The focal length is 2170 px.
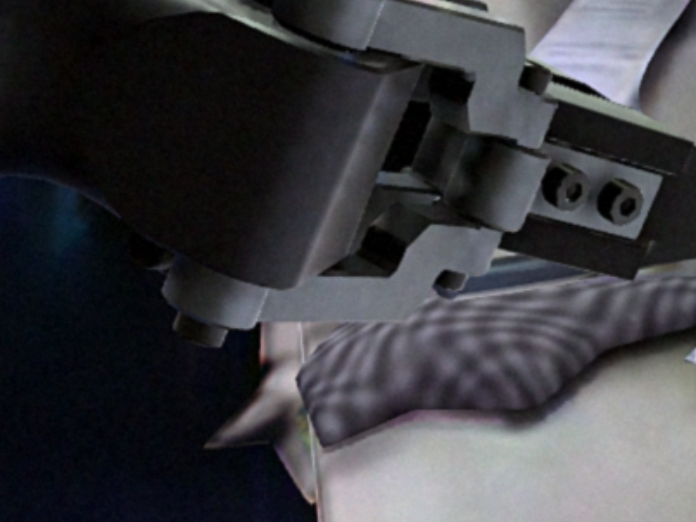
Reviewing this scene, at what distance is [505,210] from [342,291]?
0.089ft

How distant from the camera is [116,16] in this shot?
0.212 metres

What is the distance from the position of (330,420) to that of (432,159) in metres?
0.145

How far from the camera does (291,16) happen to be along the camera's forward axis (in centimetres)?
21.1

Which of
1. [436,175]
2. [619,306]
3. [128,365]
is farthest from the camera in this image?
[128,365]

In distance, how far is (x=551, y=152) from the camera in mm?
269

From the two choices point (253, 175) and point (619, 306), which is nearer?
point (253, 175)

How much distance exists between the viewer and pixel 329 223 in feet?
0.720

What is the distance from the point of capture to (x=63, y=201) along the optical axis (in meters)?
1.100

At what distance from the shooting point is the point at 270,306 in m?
0.225

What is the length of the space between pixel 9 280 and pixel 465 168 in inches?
35.09

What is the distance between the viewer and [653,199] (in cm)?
29.0

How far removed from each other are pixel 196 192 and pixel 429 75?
0.158ft

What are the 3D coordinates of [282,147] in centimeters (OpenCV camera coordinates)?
(-0.6, -1.1, 21.0)

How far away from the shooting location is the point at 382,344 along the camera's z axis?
1.353ft

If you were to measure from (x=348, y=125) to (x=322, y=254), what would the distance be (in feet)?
0.057

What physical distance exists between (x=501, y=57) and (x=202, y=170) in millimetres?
45

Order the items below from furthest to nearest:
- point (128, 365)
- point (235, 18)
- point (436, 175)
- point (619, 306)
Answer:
point (128, 365), point (619, 306), point (436, 175), point (235, 18)

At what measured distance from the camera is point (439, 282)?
0.840ft

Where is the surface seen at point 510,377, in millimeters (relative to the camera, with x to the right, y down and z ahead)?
(30, 21, 400)

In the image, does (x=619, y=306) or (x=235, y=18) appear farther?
(x=619, y=306)

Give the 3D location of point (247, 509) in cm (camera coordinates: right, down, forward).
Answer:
(-5.6, 13.9, 121.4)
